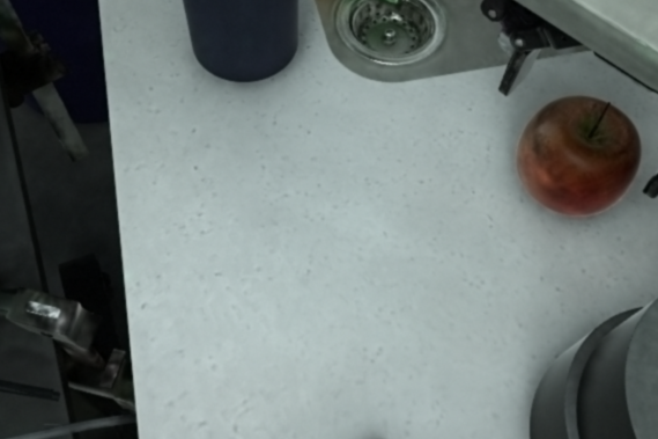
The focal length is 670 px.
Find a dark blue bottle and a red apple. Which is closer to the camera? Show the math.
Dark blue bottle: pixel (231, 26), depth ≈ 39.3 cm
Red apple: pixel (589, 165), depth ≈ 35.5 cm
Comparison: 35.5 < 39.3
Closer: red apple
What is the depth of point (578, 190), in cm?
36.2
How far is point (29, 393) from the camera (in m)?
0.317
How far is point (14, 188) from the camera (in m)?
0.435
